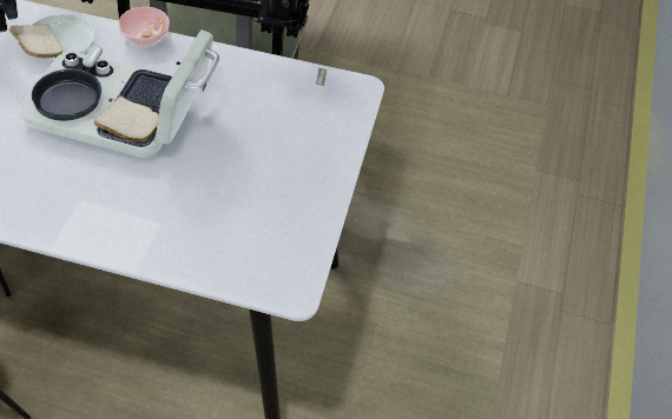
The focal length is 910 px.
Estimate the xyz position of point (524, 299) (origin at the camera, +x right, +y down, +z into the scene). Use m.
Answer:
(0.576, 0.277, 2.866)

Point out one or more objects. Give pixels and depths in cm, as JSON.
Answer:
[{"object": "pink bowl", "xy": [130, 30], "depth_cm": 235.7}, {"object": "light green breakfast machine", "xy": [169, 95], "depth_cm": 190.2}, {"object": "bread slice", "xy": [38, 35], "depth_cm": 228.5}, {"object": "black round frying pan", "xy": [66, 102], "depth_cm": 211.9}]

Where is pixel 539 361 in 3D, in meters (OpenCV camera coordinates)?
(0.591, 0.445, 2.726)

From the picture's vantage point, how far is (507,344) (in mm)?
2754

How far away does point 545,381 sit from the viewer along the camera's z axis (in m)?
2.685

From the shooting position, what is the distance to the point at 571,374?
8.887ft

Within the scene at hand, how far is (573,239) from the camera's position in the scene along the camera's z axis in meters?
3.041

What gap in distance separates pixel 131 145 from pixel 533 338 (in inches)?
54.73

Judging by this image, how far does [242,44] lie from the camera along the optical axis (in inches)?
109.64

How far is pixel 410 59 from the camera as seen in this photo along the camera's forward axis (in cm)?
355.5

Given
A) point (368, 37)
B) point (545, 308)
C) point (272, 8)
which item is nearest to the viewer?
point (272, 8)

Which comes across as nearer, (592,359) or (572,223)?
(592,359)

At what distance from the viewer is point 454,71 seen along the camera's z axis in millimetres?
3532

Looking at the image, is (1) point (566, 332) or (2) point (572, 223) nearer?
(1) point (566, 332)

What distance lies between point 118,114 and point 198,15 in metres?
1.136

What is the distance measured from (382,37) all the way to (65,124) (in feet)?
6.011

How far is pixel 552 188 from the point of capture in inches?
125.13

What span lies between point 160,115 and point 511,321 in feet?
4.483
